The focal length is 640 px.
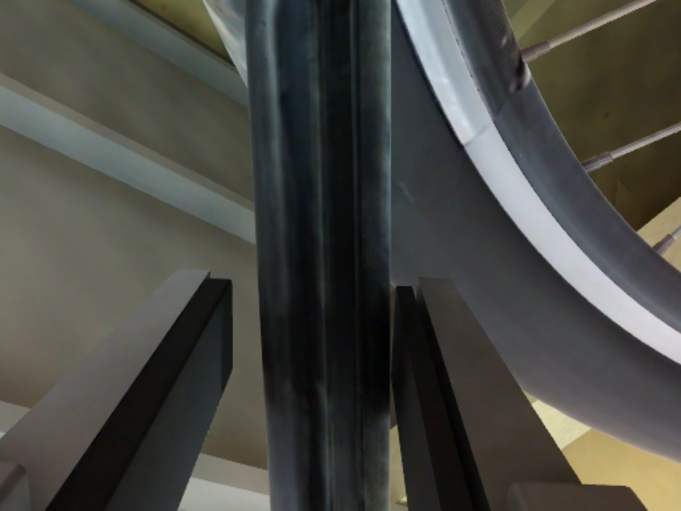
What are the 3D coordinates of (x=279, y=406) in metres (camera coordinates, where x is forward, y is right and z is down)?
(0.069, -0.006, 0.016)

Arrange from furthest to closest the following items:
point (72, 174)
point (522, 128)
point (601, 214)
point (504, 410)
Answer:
1. point (72, 174)
2. point (601, 214)
3. point (522, 128)
4. point (504, 410)

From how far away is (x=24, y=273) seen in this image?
4.698 feet

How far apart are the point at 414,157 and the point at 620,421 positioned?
5.36 inches

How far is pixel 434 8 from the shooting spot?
157 millimetres

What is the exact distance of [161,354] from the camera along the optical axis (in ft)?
0.192

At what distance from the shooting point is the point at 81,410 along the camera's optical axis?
1.90 inches

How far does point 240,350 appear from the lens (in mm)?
1738

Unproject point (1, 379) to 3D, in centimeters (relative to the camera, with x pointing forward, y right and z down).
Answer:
(123.6, -64.3, 23.4)

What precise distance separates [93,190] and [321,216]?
6.067 feet

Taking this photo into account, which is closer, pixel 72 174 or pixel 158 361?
pixel 158 361

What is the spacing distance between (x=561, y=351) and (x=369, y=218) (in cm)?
17.5

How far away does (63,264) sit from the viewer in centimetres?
152.4

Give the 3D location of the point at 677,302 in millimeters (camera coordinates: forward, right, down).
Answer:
(223, 116, 16)

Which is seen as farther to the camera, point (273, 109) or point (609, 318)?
point (609, 318)

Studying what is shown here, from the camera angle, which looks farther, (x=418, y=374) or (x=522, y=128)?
(x=522, y=128)

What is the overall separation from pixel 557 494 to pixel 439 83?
0.148 meters

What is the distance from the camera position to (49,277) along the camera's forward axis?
1.472 meters

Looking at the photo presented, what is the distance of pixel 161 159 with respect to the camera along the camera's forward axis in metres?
1.892

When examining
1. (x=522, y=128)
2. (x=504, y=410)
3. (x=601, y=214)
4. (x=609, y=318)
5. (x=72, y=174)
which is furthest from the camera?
(x=72, y=174)

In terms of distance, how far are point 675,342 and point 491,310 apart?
7.7 centimetres

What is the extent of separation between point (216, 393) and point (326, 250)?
0.022 m

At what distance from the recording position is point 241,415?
5.204 ft
